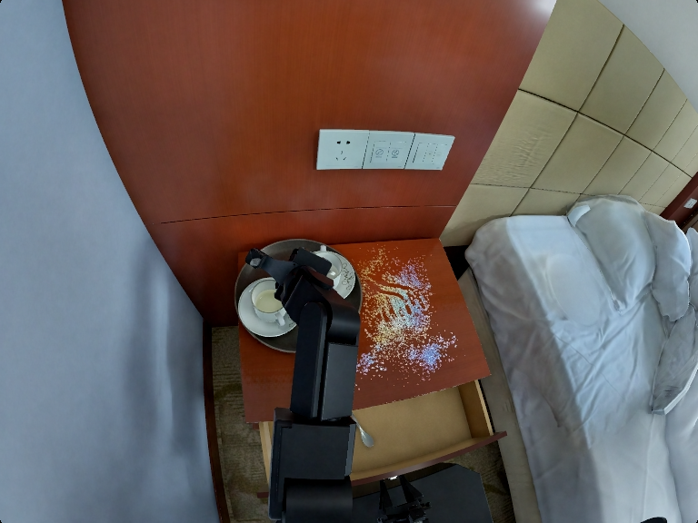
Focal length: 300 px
Query: How distant is the white pillow seen at (625, 253) from the white bedding seen at (554, 370)? I need it in cm. Leave out the unit.
Result: 56.3
Query: how far away is the white pillow seen at (625, 253) from the camera in this shot
I need it in cm. Leave out the unit.
Result: 75.0
Query: What's the camera-distance offset of the spot at (527, 77) beyond the spot at (348, 45)? I need it in cm. Leave out the unit.
Result: 12.3
Query: What's the distance to the spot at (258, 508) from the camera position? I need it in cm. Leave out the unit.
Result: 71.4
Query: What's the camera depth reading for the white bedding seen at (554, 370)? I need it in cm. Leave out the unit.
Result: 62.5
Query: Give the depth of the spot at (588, 251) relative to the camera. I need it in cm. Leave out the unit.
Result: 84.7
Query: depth of the spot at (408, 192)
I need it in cm. Leave out the unit.
Result: 64.7
Query: If you measured straight from the spot at (408, 192) to the spot at (527, 77) with a ruler, what would you get? I need it in cm. Leave out the unit.
Result: 38.7
